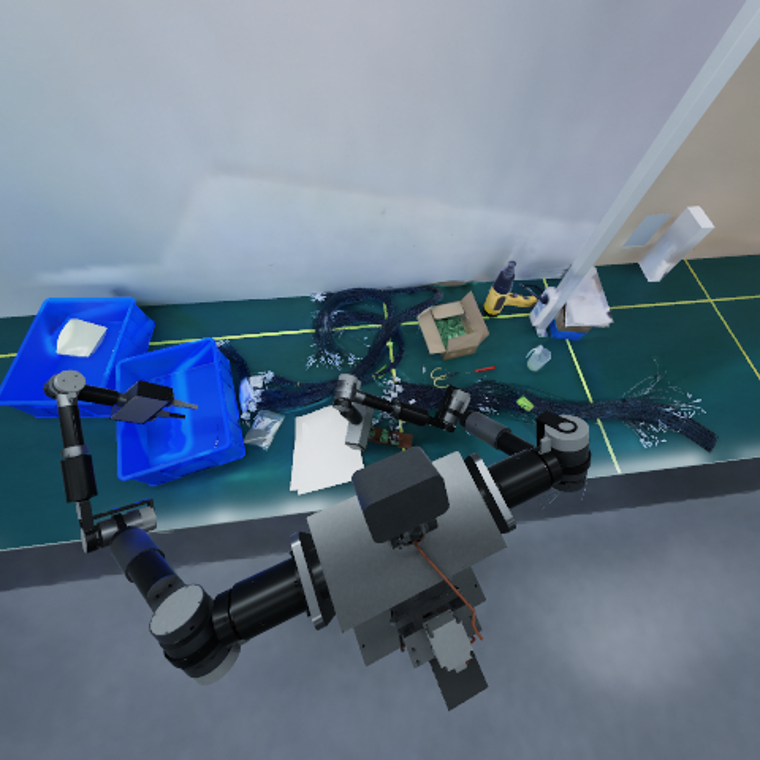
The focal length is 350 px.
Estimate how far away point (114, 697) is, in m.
1.48
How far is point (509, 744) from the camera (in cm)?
146.1
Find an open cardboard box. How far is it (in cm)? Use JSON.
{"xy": [467, 345], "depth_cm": 133.2}
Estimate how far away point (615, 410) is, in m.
1.31
